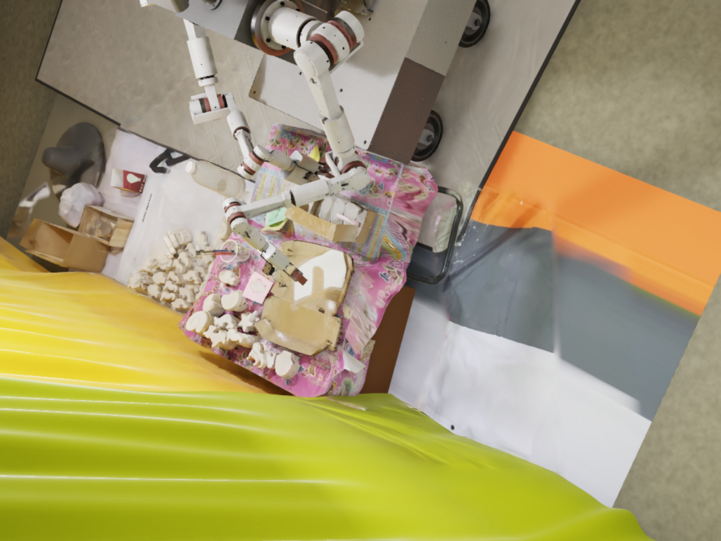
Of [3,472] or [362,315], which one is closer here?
[3,472]

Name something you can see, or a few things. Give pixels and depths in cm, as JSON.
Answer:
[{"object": "clear plastic bottle", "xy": [225, 185], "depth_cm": 395.0}, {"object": "brown cardboard box", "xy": [52, 237], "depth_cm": 454.7}, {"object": "flattened cardboard box", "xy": [305, 334], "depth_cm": 326.9}, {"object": "dark round pedestal", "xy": [63, 159], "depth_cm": 457.2}]

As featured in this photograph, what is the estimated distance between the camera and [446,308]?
3.35 metres

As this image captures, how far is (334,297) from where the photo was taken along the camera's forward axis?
3234 mm

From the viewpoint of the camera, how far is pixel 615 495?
114.90 inches

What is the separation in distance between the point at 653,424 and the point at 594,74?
0.99 metres

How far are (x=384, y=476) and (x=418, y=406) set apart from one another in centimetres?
68.9

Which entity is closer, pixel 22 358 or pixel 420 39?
pixel 22 358

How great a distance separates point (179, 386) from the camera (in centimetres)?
312.8

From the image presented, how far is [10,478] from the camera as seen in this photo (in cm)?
188.9

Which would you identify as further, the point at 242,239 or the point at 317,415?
the point at 242,239

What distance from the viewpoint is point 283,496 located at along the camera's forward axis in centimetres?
229.3

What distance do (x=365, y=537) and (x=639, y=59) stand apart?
5.083ft

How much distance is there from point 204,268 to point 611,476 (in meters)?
1.77

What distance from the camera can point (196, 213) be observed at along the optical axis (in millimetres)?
4156

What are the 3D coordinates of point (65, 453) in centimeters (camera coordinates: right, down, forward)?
(-55.7, 34.5, 209.9)

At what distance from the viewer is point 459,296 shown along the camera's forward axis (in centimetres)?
332.9

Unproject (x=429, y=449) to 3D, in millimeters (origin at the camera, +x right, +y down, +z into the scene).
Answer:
(188, 487, 3016)
